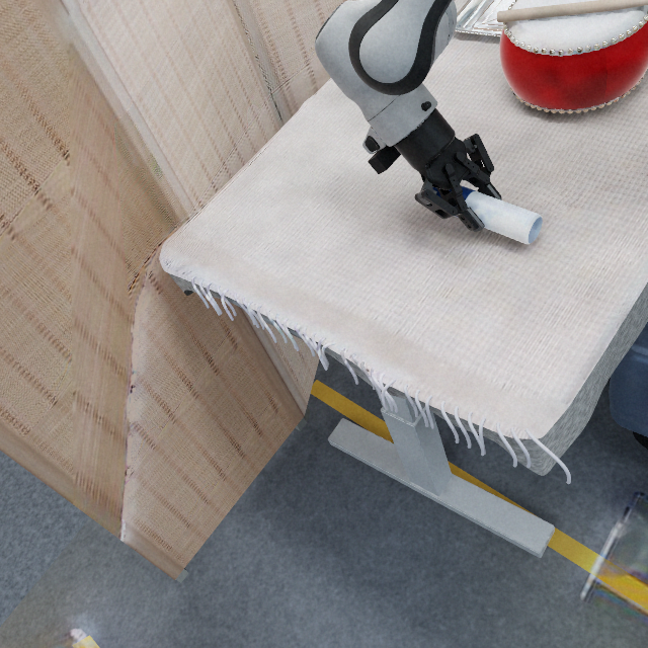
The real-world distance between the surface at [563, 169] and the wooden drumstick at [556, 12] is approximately 24.1 cm.
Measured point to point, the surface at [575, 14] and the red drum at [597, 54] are 8.3 cm apart.
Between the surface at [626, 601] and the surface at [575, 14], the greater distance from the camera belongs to the surface at [626, 601].
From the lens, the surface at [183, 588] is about 158.7 cm away.
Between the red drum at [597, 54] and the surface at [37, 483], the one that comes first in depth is the red drum at [597, 54].
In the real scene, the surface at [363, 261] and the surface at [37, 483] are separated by 133.0 cm, point to point.
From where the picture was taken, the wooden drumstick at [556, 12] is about 103.4 cm away.
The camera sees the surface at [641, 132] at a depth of 102.9 cm.
